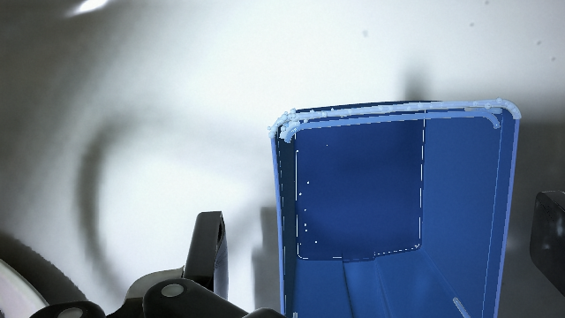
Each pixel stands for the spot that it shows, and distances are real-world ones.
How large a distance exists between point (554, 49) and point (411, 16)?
0.05m

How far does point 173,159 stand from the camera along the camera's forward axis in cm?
18.3

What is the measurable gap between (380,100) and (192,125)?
0.06m

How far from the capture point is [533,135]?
0.609ft

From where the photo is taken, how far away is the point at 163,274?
12.5cm

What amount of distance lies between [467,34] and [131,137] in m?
0.11

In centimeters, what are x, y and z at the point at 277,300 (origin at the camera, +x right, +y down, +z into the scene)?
(-0.2, 5.1, 20.2)

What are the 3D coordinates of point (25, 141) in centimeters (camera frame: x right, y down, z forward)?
(-8.2, -0.5, 17.9)

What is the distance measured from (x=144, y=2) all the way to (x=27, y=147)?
60 millimetres

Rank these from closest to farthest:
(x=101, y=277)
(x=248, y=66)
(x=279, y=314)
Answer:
1. (x=279, y=314)
2. (x=248, y=66)
3. (x=101, y=277)

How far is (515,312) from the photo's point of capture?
0.683ft

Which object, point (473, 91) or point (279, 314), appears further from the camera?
point (473, 91)

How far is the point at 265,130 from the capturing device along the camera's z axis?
18.1 centimetres

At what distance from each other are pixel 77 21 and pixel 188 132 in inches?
1.85

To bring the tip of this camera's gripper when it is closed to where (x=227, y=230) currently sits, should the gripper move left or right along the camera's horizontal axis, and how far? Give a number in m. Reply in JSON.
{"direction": "left", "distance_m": 0.045}

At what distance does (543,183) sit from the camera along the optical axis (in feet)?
0.63

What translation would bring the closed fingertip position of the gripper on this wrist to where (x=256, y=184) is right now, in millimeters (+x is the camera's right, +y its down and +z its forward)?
(-35, -8, 17)

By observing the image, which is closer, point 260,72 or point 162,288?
point 162,288

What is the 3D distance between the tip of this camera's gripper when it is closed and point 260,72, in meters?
0.05

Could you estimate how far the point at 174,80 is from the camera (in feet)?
0.57

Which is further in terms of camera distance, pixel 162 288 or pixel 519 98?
pixel 519 98

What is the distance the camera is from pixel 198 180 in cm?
18.5

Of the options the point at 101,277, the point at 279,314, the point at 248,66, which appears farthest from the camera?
the point at 101,277

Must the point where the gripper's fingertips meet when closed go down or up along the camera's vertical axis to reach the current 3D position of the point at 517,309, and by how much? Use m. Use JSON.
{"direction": "down", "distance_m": 0.040}

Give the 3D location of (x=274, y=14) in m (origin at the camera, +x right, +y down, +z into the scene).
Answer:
(-0.002, -0.044, 0.170)

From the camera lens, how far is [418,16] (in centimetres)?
17.2

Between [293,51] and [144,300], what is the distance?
0.309 feet
